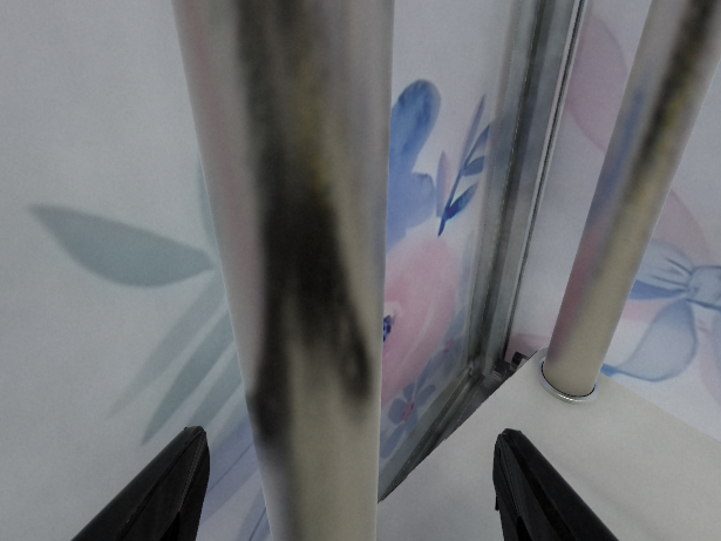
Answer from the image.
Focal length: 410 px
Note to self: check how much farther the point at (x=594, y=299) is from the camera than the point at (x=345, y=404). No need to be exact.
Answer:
12 centimeters.
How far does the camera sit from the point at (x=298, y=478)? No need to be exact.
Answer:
8 centimeters.
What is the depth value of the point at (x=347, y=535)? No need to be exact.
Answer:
9 centimeters.
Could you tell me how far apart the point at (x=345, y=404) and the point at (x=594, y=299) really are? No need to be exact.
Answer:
16 centimeters.
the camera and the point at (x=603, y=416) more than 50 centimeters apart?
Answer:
No.
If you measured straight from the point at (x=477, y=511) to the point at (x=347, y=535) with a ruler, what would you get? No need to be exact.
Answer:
11 centimeters.
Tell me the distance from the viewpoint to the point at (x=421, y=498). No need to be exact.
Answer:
19 centimeters.
